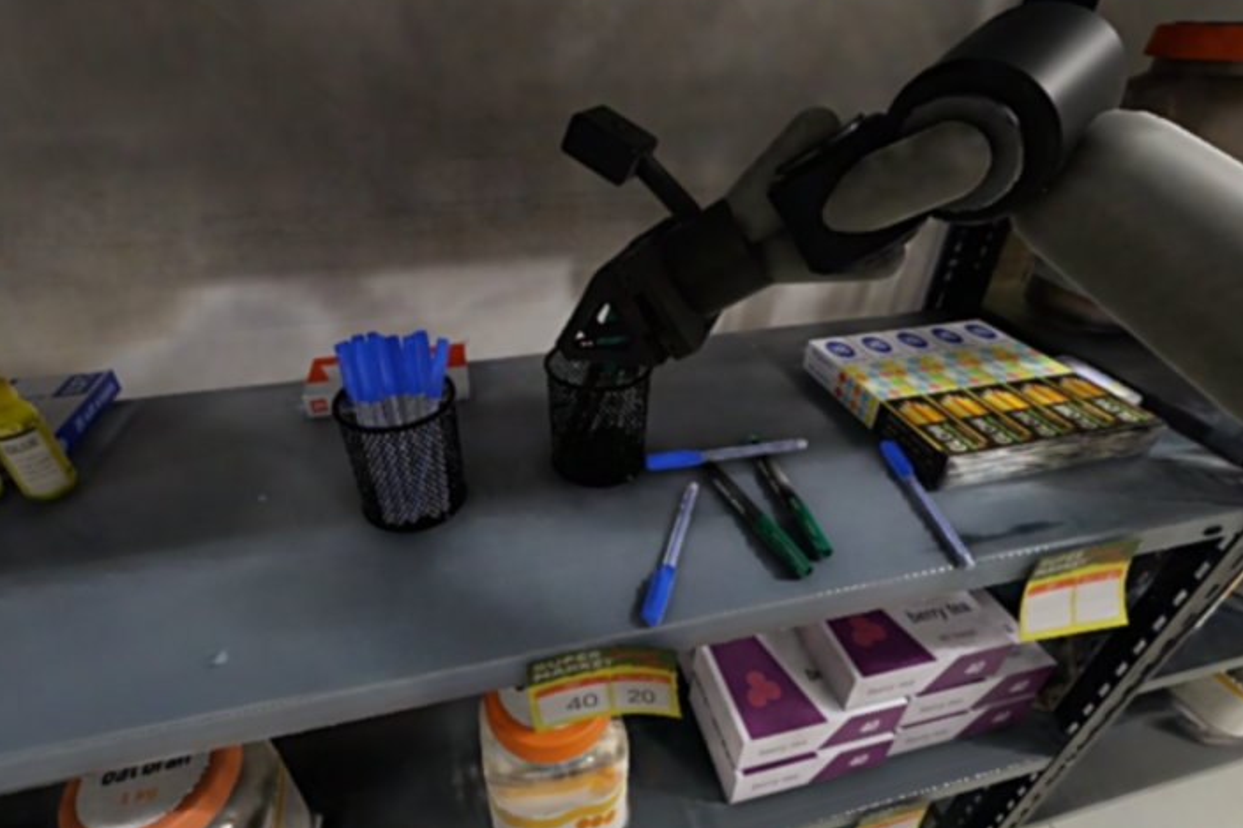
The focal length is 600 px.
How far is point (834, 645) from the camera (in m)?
0.607
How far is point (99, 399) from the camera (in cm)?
58.5
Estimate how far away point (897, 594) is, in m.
0.420
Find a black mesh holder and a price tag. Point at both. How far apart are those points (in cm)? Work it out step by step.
Black mesh holder: at (599, 479), depth ≈ 49.6 cm
Price tag: at (627, 689), depth ≈ 39.7 cm
Gap in the image plane ≈ 12.8 cm
Depth gap = 49.6 − 39.7 = 9.9 cm
Total distance = √(gap in the image plane² + depth gap²) = √(12.8² + 9.9²) = 16.2 cm
